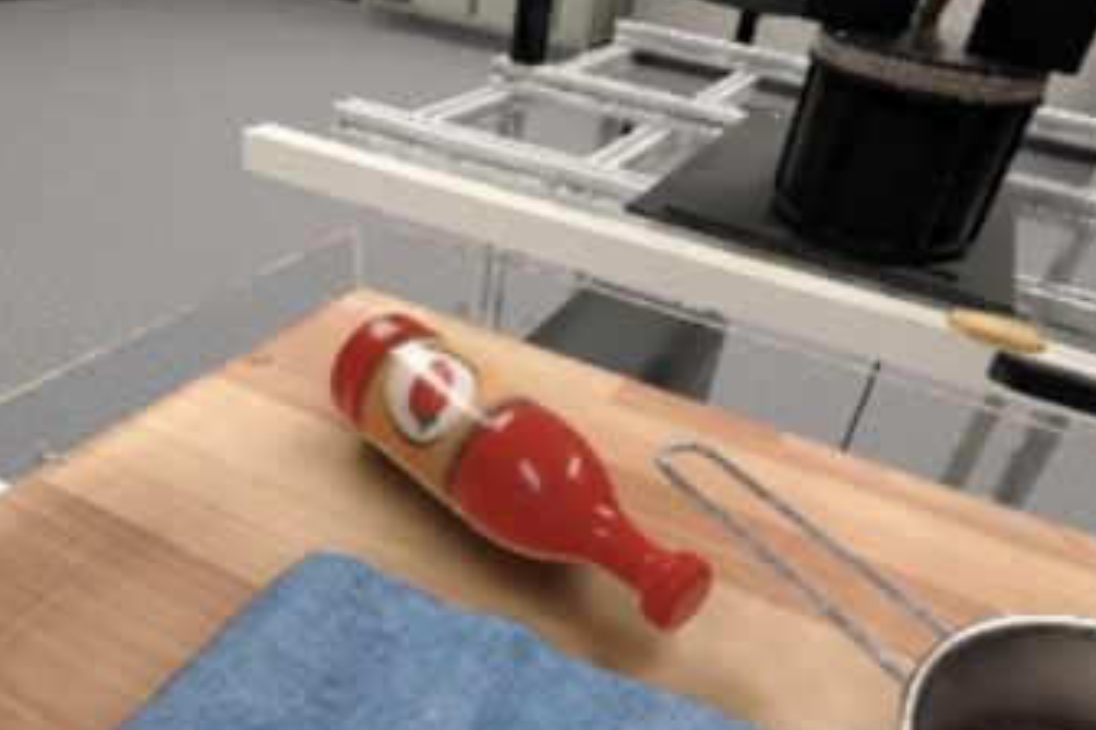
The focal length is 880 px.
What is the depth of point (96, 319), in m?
1.467
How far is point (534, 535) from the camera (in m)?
0.193
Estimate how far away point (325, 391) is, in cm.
26.1
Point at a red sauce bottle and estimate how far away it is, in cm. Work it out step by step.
Location: (489, 420)
Endpoints: (482, 533), (562, 416)
Size in the image = sqrt((562 - 482)^2 + (533 - 416)^2) = 142 px
Actual size: about 3.3 cm
Distance from the camera = focal length * actual size / size in the image = 880 * 3.3 / 142 = 20.5 cm
